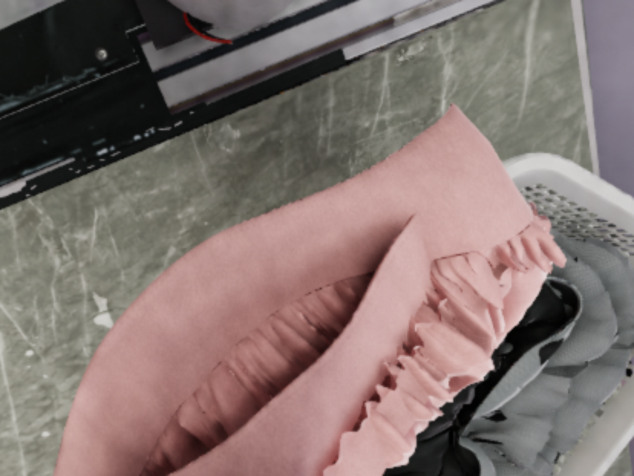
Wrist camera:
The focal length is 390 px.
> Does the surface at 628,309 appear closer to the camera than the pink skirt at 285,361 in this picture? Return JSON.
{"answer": false}
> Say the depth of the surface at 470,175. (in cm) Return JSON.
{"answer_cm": 12.8}
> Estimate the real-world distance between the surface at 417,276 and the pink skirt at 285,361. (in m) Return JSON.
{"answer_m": 0.052}
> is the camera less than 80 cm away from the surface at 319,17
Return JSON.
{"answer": true}
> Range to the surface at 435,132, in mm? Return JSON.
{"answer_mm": 132}
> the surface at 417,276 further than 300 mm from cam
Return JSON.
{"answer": false}
